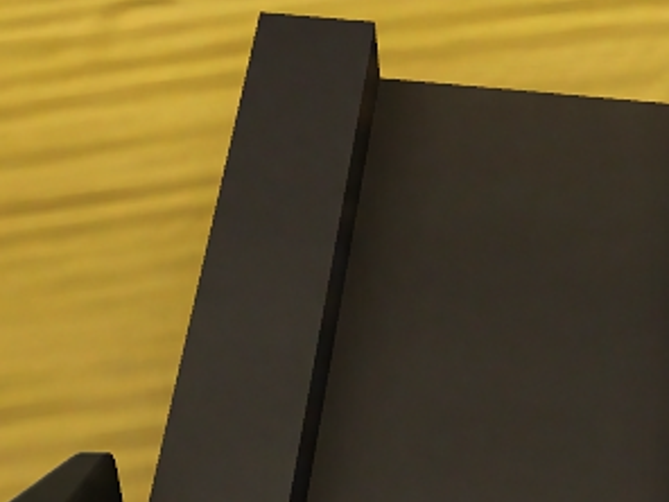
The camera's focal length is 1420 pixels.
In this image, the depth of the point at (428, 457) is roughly 12.7 cm.
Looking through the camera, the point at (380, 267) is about 13.7 cm away.
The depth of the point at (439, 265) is 13.7 cm.
